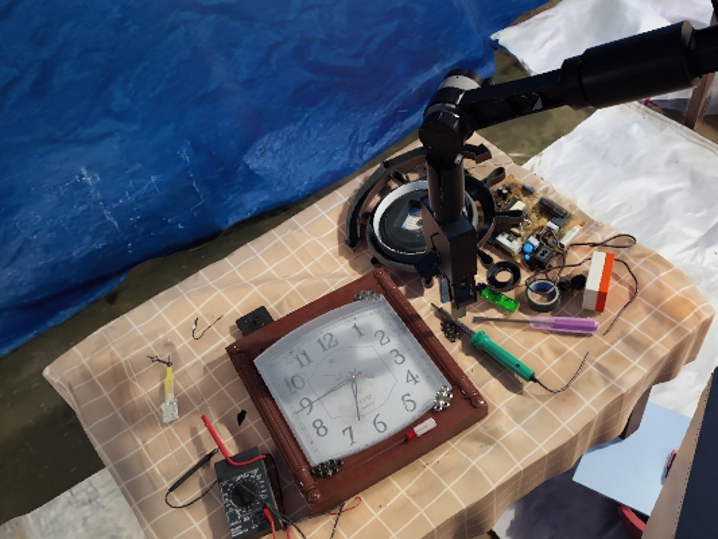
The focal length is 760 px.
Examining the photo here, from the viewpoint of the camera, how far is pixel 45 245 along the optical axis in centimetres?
206.4

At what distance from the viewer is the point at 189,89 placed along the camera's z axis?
6.848 feet

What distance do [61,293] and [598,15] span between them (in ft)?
6.385

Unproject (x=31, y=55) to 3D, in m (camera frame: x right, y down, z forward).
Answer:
(-0.845, -0.552, 1.982)

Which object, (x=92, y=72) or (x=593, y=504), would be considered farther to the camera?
(x=92, y=72)

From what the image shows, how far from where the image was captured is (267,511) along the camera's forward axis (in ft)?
3.469

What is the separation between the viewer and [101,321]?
6.813ft

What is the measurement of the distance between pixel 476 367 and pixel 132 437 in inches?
21.68

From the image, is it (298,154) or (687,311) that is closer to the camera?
(687,311)

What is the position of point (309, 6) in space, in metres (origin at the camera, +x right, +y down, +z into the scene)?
(-0.149, -0.790, 2.286)

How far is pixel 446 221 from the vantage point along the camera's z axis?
1.012m

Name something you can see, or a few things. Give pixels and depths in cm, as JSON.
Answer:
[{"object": "green soldering iron", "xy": [499, 353], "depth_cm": 117.7}, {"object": "brown square wall clock", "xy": [385, 376], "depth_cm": 116.5}]

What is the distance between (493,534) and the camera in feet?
5.169

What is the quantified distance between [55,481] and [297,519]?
0.953m

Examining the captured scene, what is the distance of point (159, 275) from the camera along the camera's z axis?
2152 millimetres

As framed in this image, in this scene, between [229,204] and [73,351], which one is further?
[229,204]

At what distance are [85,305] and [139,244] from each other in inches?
8.67

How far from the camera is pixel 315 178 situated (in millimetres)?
2255
